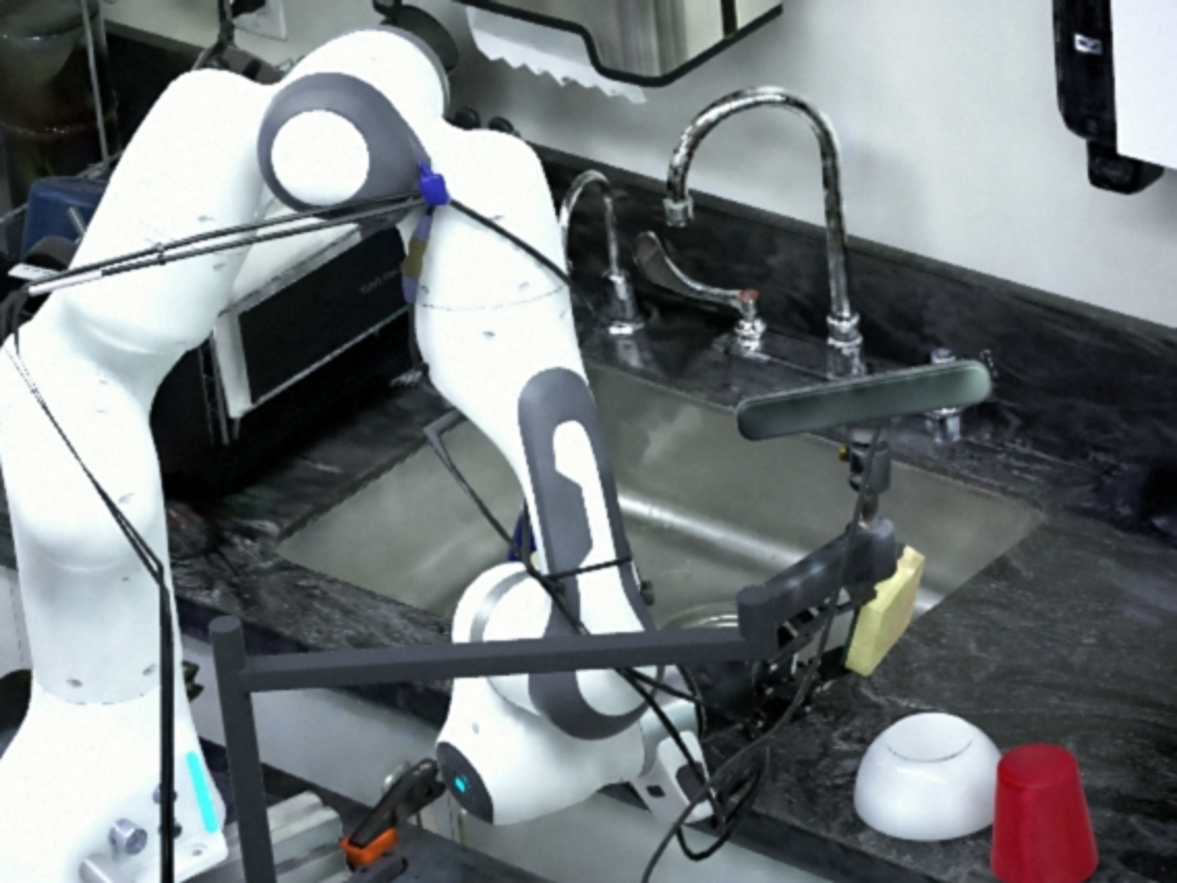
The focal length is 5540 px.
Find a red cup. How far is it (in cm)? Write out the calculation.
Position in the image: (1035, 842)
Endpoints: (994, 818), (1089, 818)
Apparent span = 1089 - 994 = 95 px
True span ≈ 6.8 cm
Distance from the camera = focal length × true span / apparent span = 5540 × 6.8 / 95 = 396.5 cm
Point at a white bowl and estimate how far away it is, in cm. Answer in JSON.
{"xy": [916, 755], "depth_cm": 406.5}
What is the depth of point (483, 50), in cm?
467.0
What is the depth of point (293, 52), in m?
5.05
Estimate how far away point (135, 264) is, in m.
3.76
